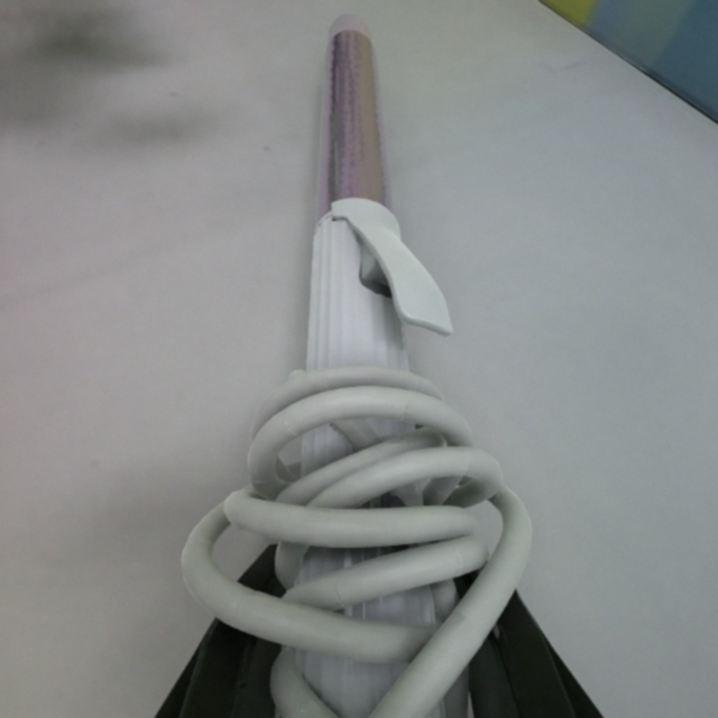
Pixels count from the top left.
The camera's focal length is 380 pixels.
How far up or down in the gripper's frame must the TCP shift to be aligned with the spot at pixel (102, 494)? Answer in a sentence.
The up/down offset of the spot at pixel (102, 494) from the tool axis, in the gripper's frame, is 1.6 cm down.
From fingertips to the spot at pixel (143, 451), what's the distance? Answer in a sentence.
Measured at the fingertips, my distance to the spot at pixel (143, 451) is 9.4 cm.
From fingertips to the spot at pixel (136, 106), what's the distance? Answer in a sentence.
Measured at the fingertips, my distance to the spot at pixel (136, 106) is 26.0 cm.
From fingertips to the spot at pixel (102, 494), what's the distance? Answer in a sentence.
Measured at the fingertips, my distance to the spot at pixel (102, 494) is 9.9 cm.
